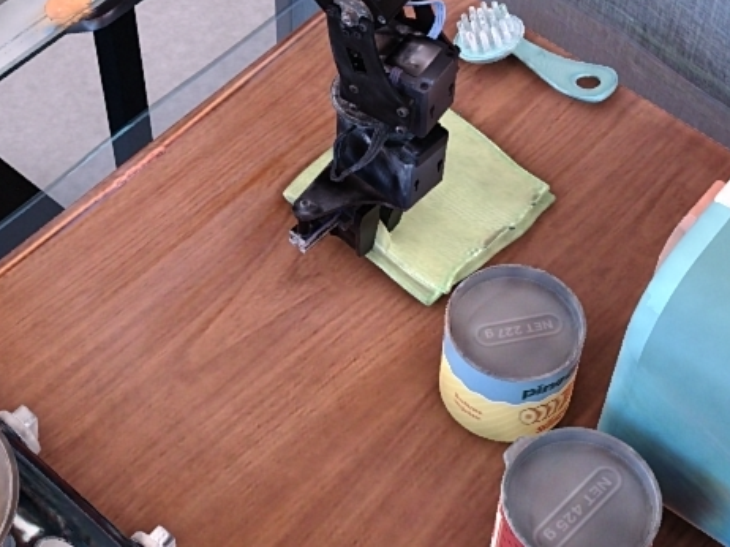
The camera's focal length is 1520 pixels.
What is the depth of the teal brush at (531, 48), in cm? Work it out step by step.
Actual size ≈ 9.7 cm
Edge pixels: (456, 22), (617, 79)
Apparent size = √((617 - 456)² + (79 - 22)²) = 171 px
Distance from the camera = focal length × actual size / apparent size = 1520 × 9.7 / 171 = 86.2 cm
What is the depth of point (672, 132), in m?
0.849
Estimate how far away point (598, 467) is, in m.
0.636
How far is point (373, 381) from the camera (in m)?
0.749
